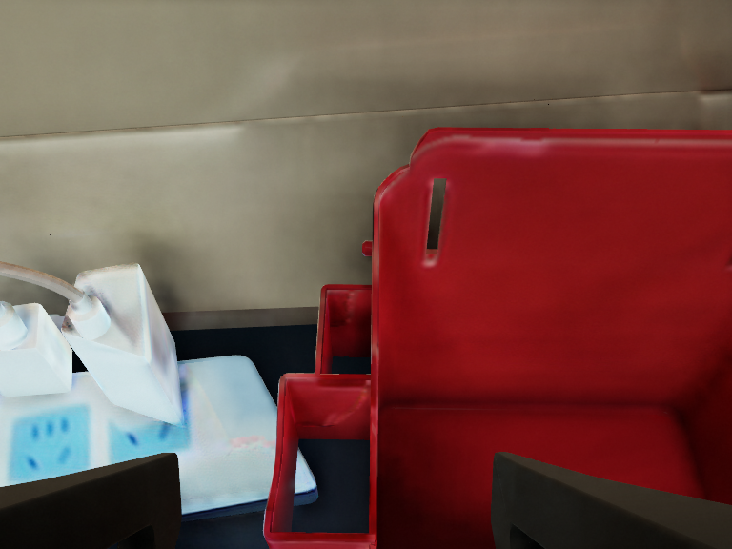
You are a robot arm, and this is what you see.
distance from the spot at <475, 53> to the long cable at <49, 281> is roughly 7in
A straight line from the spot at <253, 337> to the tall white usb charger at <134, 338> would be 4in long.
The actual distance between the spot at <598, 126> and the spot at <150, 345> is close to 8in.
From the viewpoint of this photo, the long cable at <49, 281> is 8in away.
